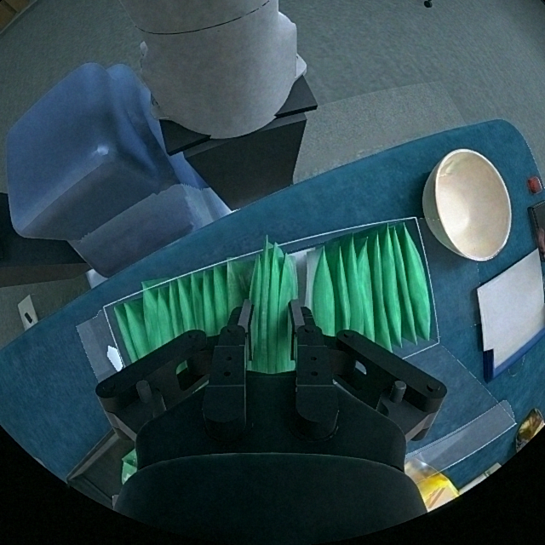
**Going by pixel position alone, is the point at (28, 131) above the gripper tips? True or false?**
True.

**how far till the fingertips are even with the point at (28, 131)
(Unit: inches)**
~4.8in.

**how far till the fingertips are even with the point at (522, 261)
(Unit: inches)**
~3.7in.

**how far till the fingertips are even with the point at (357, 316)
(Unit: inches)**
~0.5in.

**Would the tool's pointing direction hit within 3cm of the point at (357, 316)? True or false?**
False.

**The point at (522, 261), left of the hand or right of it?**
Right.

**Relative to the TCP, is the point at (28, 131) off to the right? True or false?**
False.

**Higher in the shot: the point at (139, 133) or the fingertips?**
The point at (139, 133).

